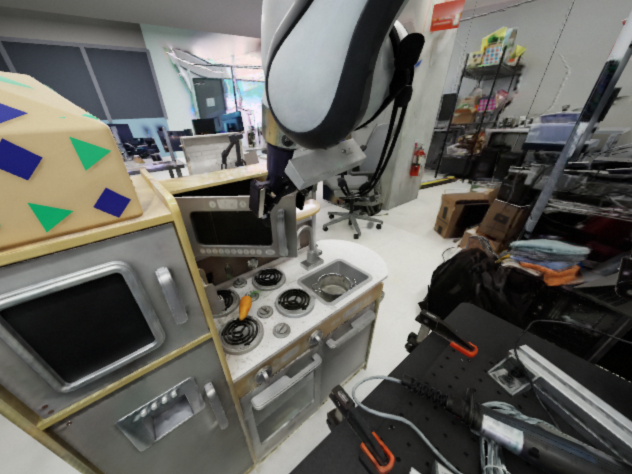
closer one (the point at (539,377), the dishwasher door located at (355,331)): The point at (539,377)
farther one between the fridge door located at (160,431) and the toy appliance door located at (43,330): The fridge door
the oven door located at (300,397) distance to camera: 0.81 m
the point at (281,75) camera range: 0.18 m
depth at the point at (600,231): 1.29 m
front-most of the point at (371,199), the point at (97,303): The point at (97,303)
